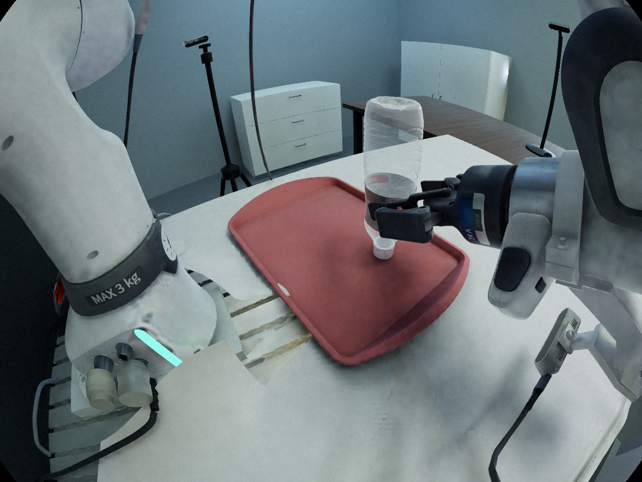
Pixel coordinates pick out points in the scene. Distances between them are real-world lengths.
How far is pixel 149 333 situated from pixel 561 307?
52.9 cm

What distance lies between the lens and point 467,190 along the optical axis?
19.7 cm

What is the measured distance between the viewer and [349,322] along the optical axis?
0.316 m

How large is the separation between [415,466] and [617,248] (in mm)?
239

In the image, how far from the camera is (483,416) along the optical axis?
205 mm

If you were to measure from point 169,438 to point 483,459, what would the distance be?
31.9 cm

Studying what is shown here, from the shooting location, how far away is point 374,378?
0.855ft

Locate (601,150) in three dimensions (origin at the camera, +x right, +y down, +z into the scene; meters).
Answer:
(0.128, -0.041, 0.068)

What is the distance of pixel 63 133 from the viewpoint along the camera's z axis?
3.89 inches

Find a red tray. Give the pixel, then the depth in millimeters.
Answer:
(384, 298), 339 millimeters

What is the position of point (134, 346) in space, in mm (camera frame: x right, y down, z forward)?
(-175, 99, 195)

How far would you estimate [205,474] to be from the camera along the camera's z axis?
178 millimetres

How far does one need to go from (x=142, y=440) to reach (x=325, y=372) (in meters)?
0.227

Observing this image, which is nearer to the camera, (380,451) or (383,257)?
(380,451)

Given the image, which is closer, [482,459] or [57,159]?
[57,159]

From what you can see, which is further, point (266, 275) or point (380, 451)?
point (266, 275)

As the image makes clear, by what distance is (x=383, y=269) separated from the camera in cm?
37.8

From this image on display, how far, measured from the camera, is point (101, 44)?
0.119 meters
